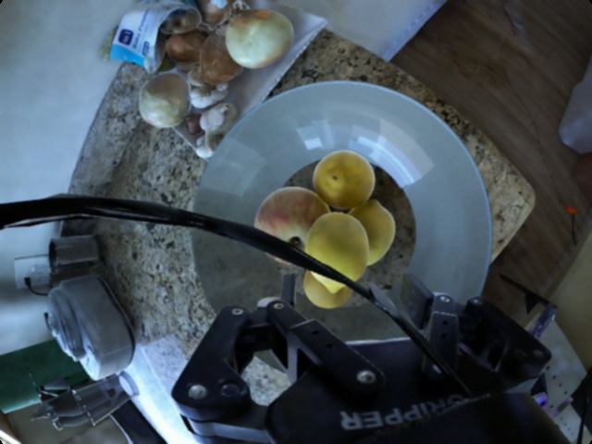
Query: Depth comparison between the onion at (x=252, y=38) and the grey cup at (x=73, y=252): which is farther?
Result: grey cup
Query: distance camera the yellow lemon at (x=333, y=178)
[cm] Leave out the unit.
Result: 22.4
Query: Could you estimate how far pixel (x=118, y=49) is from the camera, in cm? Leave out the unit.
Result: 28.7
